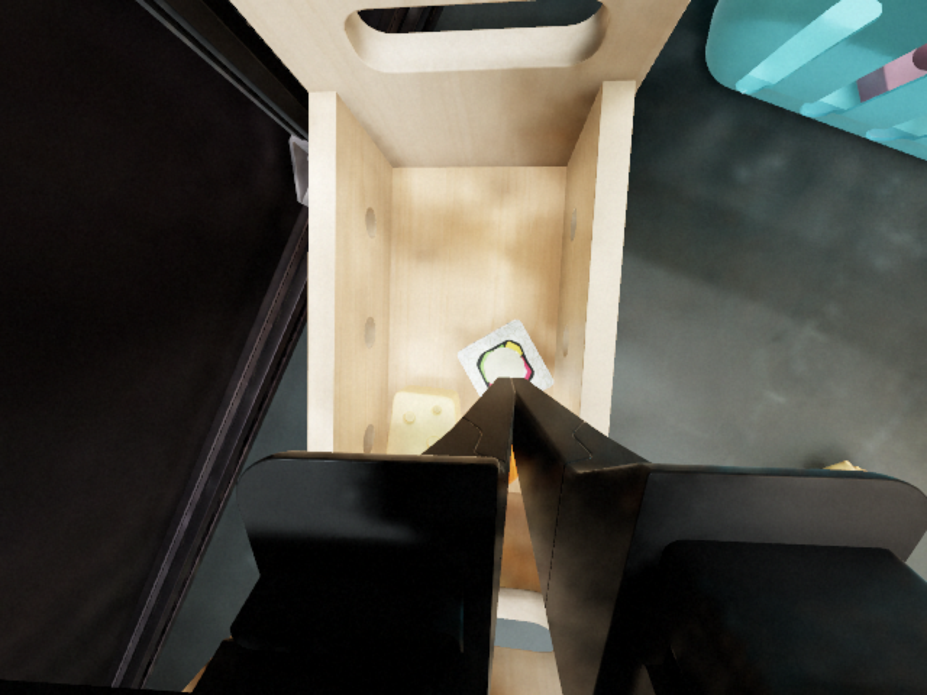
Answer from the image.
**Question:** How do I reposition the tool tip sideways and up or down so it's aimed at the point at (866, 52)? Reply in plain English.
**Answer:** Jog 12.6 centimetres right and 10.4 centimetres up.

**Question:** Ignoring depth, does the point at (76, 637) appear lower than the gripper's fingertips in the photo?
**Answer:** Yes.

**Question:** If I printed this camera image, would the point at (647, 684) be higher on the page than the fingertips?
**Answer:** No.

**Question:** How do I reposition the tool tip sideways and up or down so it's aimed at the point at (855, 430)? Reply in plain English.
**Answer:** Jog 19.6 centimetres right and 6.0 centimetres down.

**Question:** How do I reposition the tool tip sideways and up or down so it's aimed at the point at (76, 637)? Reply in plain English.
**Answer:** Jog 23.7 centimetres left and 17.6 centimetres down.

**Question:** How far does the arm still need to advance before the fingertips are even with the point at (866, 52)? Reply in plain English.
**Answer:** Still 6.6 centimetres.

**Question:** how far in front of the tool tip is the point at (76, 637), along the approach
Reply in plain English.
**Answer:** Approx. 1.6 centimetres.

